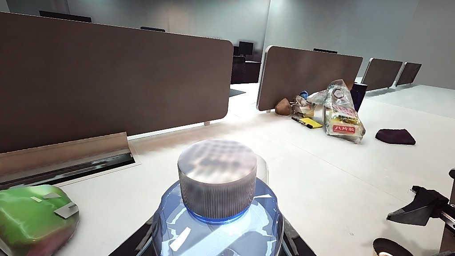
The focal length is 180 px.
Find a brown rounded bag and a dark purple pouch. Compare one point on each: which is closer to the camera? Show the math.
Brown rounded bag: pixel (284, 110), depth ~ 97.2 cm
Dark purple pouch: pixel (389, 136), depth ~ 79.6 cm
Comparison: 79.6 < 97.2
Closer to the camera: dark purple pouch
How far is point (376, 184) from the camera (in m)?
0.51
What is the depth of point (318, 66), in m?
1.13
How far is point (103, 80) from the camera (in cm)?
49.3
